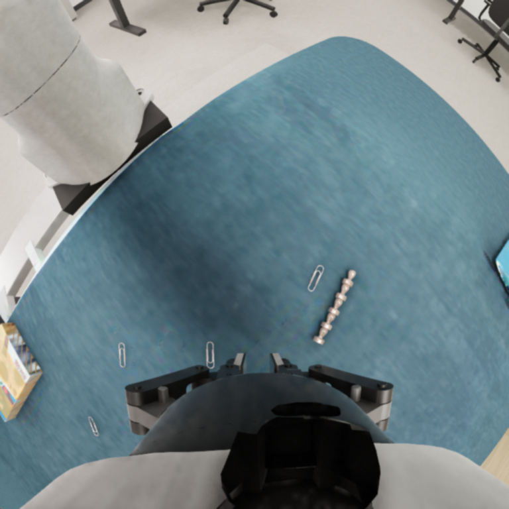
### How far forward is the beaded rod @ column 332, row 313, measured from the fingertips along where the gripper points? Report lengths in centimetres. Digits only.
4.5

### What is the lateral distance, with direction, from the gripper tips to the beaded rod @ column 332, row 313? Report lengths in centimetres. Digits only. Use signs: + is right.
7.3

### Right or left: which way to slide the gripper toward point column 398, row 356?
right

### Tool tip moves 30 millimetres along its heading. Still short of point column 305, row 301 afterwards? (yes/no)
Yes.

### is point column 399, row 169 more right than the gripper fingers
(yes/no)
Yes.

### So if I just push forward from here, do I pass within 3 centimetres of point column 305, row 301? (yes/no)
No.

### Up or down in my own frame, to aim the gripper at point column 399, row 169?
up

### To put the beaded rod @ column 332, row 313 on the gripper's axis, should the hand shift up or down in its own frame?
up

